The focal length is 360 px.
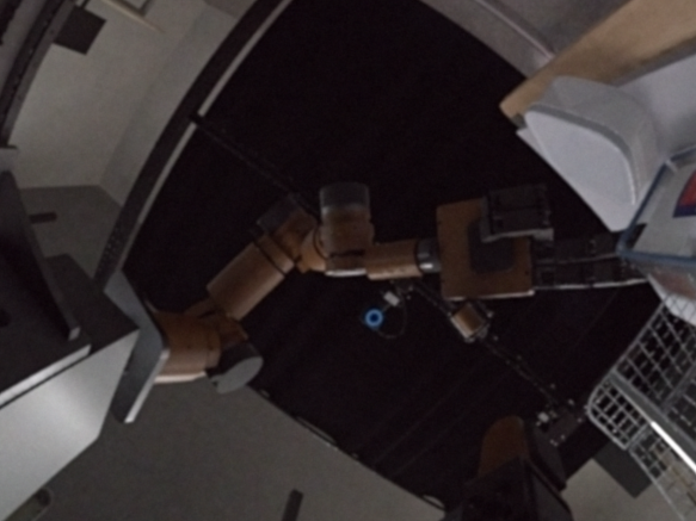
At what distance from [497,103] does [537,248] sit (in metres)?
1.22

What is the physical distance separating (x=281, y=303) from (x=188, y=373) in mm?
958

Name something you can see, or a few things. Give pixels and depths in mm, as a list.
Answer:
- blue rimmed container (677,231): 176 mm
- white plastic container (566,97): 266 mm

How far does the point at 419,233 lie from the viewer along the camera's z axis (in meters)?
1.45

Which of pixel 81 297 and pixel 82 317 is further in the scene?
pixel 81 297

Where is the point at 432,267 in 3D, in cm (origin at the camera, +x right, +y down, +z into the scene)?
(11.4, 0.9, 47.5)

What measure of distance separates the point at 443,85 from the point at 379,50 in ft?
1.03

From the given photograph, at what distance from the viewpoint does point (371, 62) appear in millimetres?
1378

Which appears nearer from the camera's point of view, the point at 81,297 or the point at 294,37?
the point at 81,297

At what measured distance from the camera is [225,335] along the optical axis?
710mm

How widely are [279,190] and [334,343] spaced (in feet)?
2.33

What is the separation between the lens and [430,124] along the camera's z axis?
1.40 meters

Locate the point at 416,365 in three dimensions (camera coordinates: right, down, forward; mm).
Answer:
(305, 466, 1540)

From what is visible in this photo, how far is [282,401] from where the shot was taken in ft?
5.36

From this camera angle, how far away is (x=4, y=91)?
241mm

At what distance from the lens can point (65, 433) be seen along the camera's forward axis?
1.038 feet

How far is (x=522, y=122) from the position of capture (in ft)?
1.60

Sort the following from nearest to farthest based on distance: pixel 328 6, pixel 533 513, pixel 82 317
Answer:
pixel 533 513, pixel 82 317, pixel 328 6
